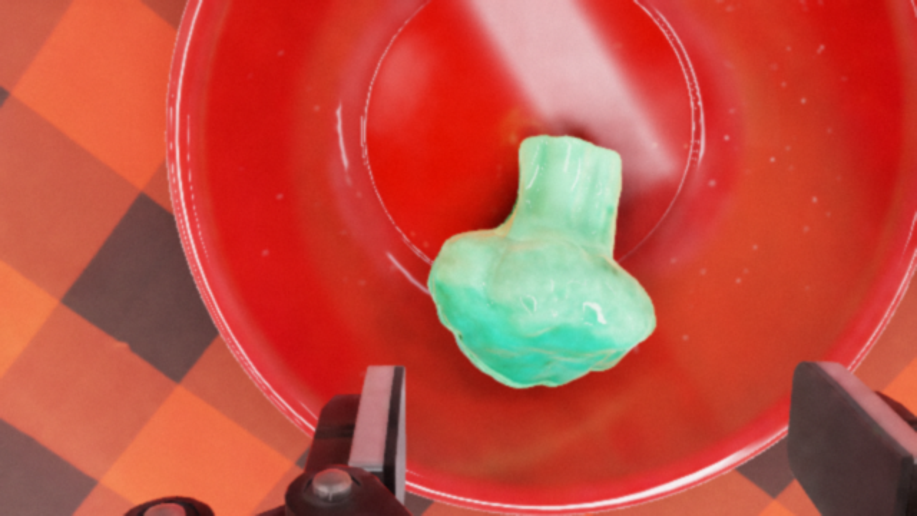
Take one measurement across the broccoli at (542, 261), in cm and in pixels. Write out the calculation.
True size ≈ 4.5 cm
Endpoints: (432, 286), (612, 246)
Size in pixels = sqrt((612 - 432)^2 + (286 - 246)^2) = 184 px
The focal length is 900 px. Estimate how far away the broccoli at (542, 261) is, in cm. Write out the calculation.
Depth = focal length * true size / size in pixels = 900 * 4.5 / 184 = 22.0 cm
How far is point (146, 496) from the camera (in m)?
0.271
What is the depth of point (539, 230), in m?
0.216
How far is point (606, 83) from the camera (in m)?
0.236
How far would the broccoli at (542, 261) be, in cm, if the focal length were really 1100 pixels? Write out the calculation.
Depth = focal length * true size / size in pixels = 1100 * 4.5 / 184 = 26.9 cm
